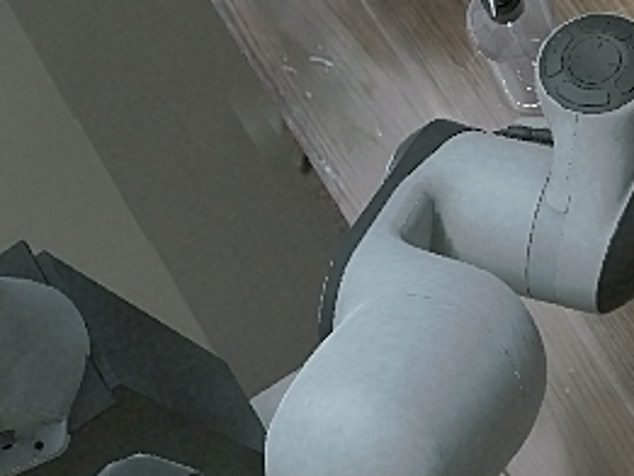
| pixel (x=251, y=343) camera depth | 2.44m |
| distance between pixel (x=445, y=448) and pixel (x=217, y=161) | 1.71m |
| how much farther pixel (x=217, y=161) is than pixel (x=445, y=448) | 1.68m |
